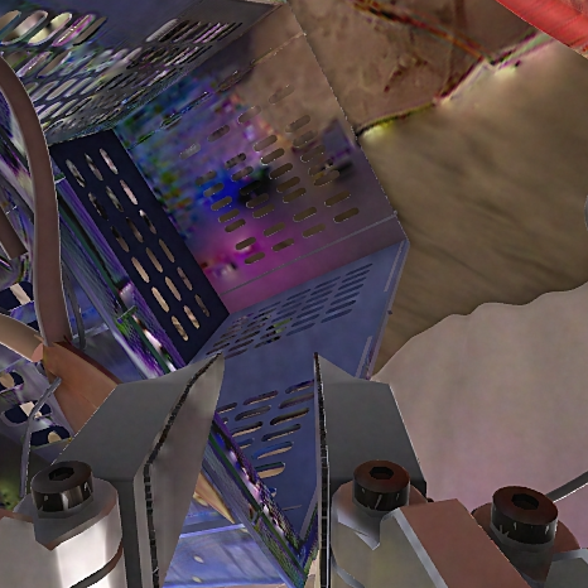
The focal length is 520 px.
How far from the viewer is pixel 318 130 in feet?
1.91

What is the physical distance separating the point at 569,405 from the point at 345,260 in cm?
32.9

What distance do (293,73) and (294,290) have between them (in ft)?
0.83

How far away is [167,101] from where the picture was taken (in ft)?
2.04

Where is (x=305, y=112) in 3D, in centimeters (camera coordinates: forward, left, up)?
(57.7, -1.3, 20.0)

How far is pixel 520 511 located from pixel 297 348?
437 millimetres

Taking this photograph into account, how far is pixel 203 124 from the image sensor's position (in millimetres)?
620

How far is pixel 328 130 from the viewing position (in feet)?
1.90

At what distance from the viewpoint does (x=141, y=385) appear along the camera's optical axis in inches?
3.32

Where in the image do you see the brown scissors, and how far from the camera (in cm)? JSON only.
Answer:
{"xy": [91, 384], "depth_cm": 20.8}

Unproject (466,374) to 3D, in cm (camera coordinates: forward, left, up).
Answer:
(44.3, -14.6, -6.8)

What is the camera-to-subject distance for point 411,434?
39.8 centimetres

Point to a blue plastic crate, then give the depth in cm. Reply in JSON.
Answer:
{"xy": [134, 338], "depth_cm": 20.8}

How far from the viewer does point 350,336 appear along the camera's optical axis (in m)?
0.45

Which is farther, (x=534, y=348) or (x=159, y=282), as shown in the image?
(x=159, y=282)

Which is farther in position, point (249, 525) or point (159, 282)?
point (159, 282)

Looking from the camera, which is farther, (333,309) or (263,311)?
(263,311)

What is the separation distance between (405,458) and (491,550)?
0.086 ft

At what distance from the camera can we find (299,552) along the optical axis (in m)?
0.25
